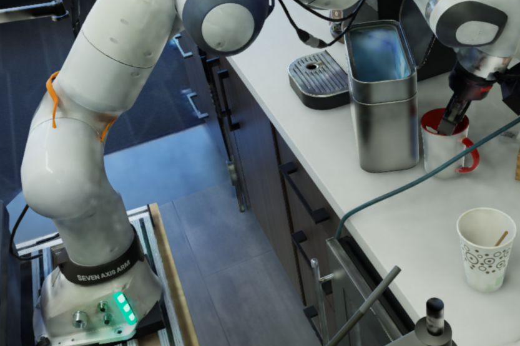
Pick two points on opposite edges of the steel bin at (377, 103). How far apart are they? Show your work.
Actual size ≈ 32.3 cm
Edges: (387, 19), (402, 170)
Size in the image = √((402 − 387)² + (170 − 19)²) = 152 px
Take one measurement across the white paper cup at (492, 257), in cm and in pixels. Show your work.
Actual size ≈ 13.2 cm
Edges: (482, 207), (498, 287)
Size in the image = √((498 − 482)² + (287 − 207)²) = 82 px
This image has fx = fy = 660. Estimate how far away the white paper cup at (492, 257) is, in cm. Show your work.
Depth = focal length × actual size / size in the image = 660 × 13.2 / 82 = 106.2 cm
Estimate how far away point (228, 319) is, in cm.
216.4
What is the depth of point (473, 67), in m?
1.106
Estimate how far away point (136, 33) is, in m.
0.863
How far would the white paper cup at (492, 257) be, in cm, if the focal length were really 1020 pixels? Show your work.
Depth = focal length × actual size / size in the image = 1020 × 13.2 / 82 = 164.2 cm
